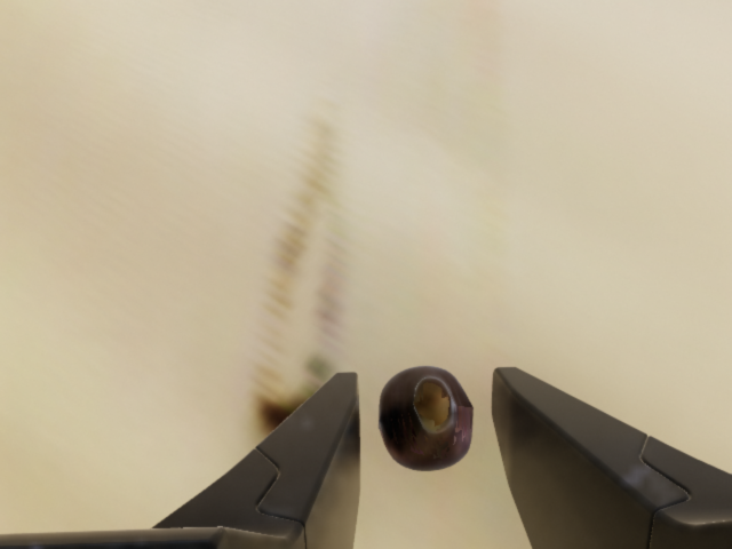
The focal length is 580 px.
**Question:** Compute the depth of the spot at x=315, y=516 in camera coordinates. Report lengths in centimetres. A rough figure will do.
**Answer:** The spot at x=315, y=516 sits 6 cm from the camera.

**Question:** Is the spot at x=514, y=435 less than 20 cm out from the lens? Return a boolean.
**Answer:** true

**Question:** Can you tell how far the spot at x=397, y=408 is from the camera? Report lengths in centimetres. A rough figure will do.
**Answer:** The spot at x=397, y=408 appears at a camera distance of 10 cm.

